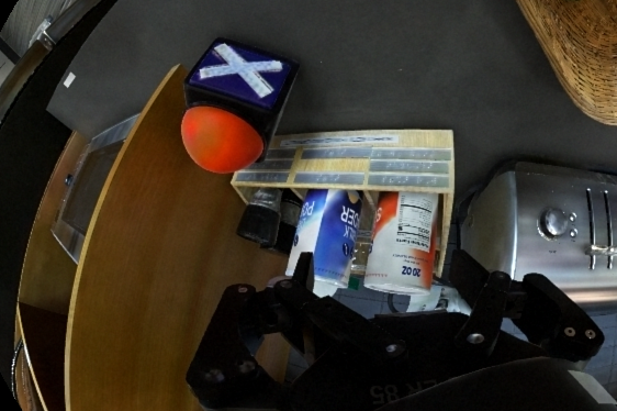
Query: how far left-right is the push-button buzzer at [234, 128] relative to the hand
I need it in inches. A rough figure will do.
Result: 5 inches to the left.
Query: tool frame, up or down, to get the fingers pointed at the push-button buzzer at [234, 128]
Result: Up.
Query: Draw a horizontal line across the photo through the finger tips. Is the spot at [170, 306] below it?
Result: Yes.
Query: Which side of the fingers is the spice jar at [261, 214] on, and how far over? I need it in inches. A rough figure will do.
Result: 5 inches to the left.
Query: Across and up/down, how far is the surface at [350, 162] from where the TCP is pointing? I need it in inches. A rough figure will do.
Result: 0 inches to the left, 2 inches up.
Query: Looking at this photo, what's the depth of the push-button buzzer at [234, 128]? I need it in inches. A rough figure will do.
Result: 8 inches.
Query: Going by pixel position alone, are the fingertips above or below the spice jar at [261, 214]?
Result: Below.
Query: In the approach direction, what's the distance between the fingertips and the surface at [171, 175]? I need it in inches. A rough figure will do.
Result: 4 inches.
